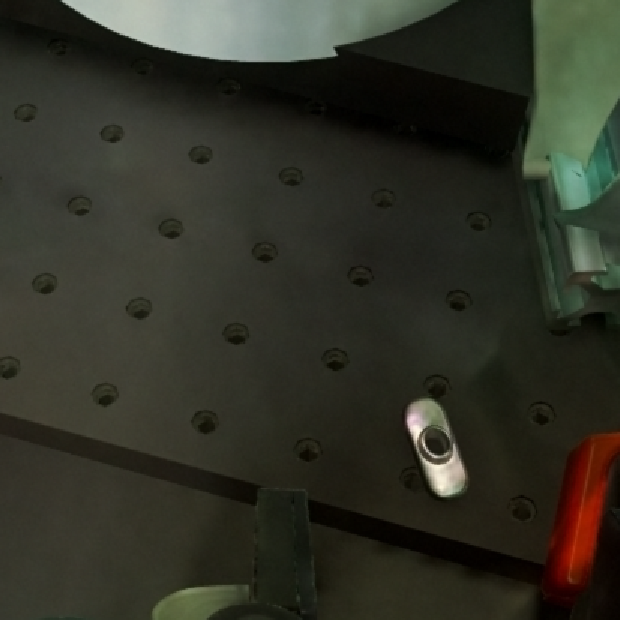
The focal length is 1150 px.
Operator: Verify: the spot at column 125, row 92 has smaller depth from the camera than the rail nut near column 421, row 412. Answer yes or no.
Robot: no
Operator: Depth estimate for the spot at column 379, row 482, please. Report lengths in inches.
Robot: 10.5 in
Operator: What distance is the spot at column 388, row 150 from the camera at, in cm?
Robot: 31.7 cm
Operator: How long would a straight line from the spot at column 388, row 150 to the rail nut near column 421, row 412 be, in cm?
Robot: 8.1 cm
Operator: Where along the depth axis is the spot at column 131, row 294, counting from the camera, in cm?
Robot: 29.0 cm
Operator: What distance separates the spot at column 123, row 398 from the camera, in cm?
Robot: 27.4 cm
